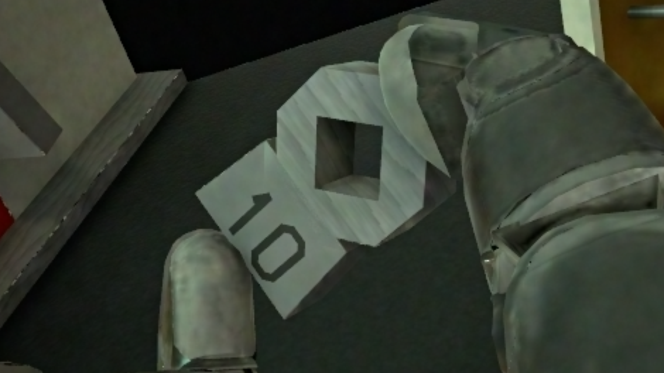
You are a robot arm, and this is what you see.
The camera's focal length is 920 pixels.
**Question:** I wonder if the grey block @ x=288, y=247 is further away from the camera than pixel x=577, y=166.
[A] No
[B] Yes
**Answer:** [B] Yes

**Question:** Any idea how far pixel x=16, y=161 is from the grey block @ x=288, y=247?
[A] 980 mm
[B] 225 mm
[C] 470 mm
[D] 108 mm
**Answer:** [B] 225 mm

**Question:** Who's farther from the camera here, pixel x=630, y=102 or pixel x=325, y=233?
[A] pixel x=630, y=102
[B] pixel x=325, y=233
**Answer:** [B] pixel x=325, y=233

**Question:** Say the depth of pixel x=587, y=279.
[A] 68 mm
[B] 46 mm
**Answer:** [A] 68 mm

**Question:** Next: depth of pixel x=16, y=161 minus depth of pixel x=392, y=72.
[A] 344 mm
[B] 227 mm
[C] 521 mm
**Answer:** [B] 227 mm

